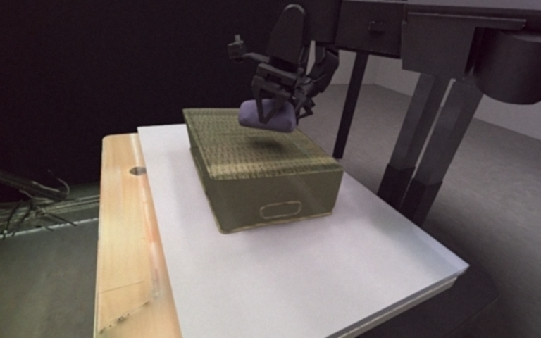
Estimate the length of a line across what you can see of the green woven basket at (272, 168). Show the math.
True span ≈ 28.2 cm
Opposite edges: (197, 173), (323, 150)
Apparent span = √((323 − 197)² + (173 − 150)²) = 128 px
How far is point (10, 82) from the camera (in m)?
1.227
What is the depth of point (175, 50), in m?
1.479
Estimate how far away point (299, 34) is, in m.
0.435
